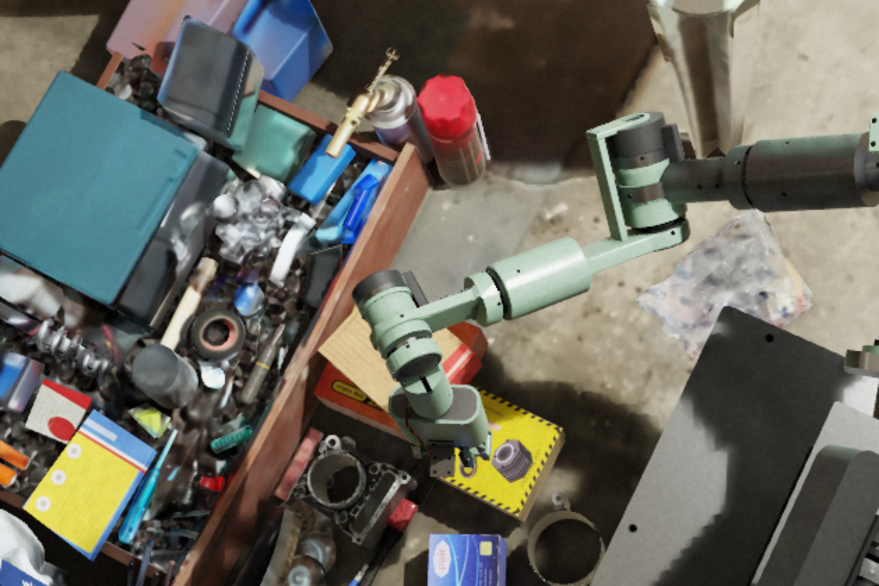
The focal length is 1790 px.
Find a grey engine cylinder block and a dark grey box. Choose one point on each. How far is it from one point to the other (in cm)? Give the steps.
Grey engine cylinder block: at (372, 518), depth ≈ 222.9 cm
Dark grey box: at (222, 69), depth ≈ 225.5 cm
Offset in the image plane ≈ 59.3 cm
Depth offset = 225.5 - 222.9 = 2.6 cm
Total distance = √(offset in the image plane² + depth offset²) = √(59.3² + 2.6²) = 59.4 cm
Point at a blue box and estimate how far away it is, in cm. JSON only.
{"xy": [452, 583], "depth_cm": 219.9}
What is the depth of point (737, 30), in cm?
203.1
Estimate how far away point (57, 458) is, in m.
2.232
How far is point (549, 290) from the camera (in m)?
1.836
